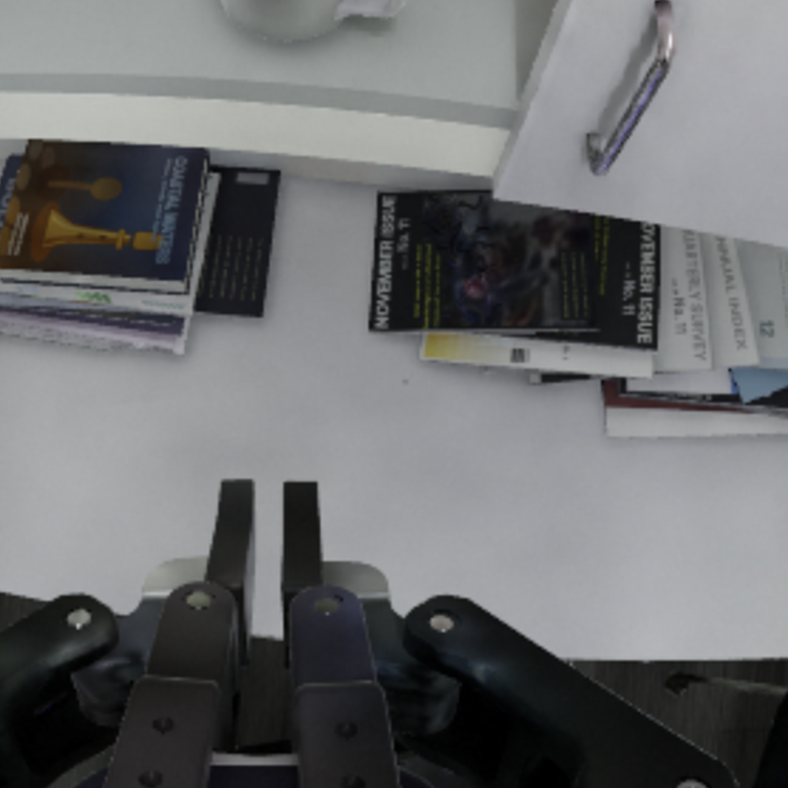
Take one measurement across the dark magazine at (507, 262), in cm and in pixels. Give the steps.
Physical size ≈ 27.3 cm
Opposite edges: (374, 262), (594, 262)
Apparent size = 594 − 374 = 220 px
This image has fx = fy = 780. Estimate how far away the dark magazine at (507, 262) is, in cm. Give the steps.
Depth = focal length × physical size ÷ apparent size = 780 × 27.3 ÷ 220 = 96.8 cm
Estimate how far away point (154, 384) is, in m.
0.913
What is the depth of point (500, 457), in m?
0.879
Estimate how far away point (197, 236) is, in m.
0.931
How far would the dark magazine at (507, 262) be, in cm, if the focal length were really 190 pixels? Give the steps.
Depth = focal length × physical size ÷ apparent size = 190 × 27.3 ÷ 220 = 23.6 cm
